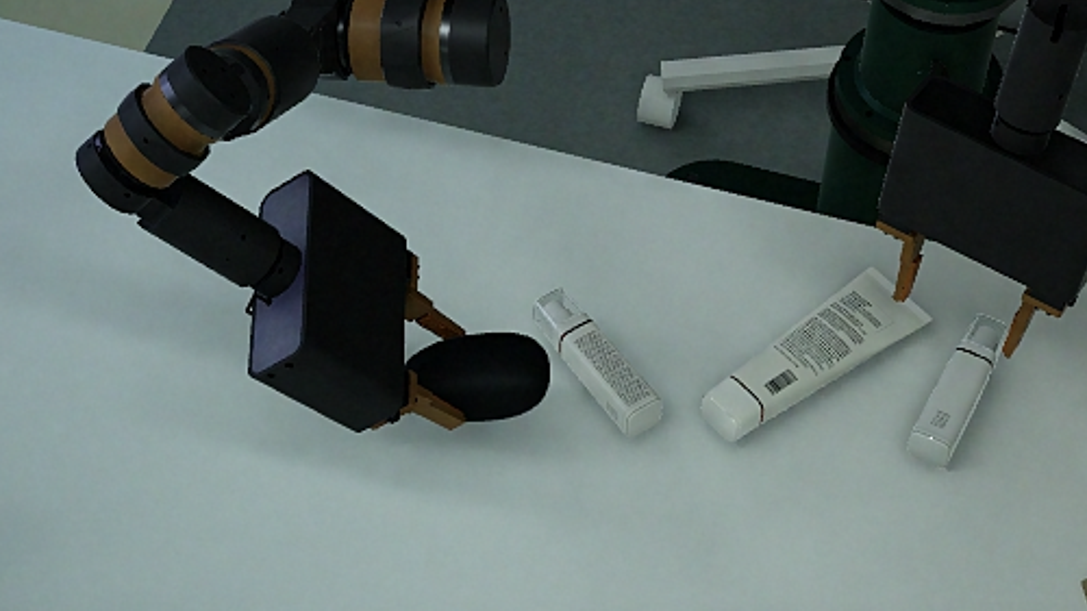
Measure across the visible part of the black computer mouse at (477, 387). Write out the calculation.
True span: about 5.9 cm
Edge pixels: (477, 332), (477, 421)
Span in pixels = 421 - 332 = 89 px
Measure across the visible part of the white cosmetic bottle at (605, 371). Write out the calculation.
True span: about 9.5 cm
Edge pixels: (564, 322), (650, 426)
Span in pixels = sqrt((650 - 564)^2 + (426 - 322)^2) = 135 px
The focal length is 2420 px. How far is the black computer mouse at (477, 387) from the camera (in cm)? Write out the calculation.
Depth = focal length * true span / span in pixels = 2420 * 5.9 / 89 = 160.4 cm
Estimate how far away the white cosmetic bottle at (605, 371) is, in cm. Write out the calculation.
Depth = focal length * true span / span in pixels = 2420 * 9.5 / 135 = 170.3 cm
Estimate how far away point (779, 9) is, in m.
2.961
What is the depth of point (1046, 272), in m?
1.510
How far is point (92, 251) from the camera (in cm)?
173.6
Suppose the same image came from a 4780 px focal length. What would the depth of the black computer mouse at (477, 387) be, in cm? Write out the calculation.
Depth = focal length * true span / span in pixels = 4780 * 5.9 / 89 = 316.9 cm
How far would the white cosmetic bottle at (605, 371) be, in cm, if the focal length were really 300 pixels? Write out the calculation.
Depth = focal length * true span / span in pixels = 300 * 9.5 / 135 = 21.1 cm
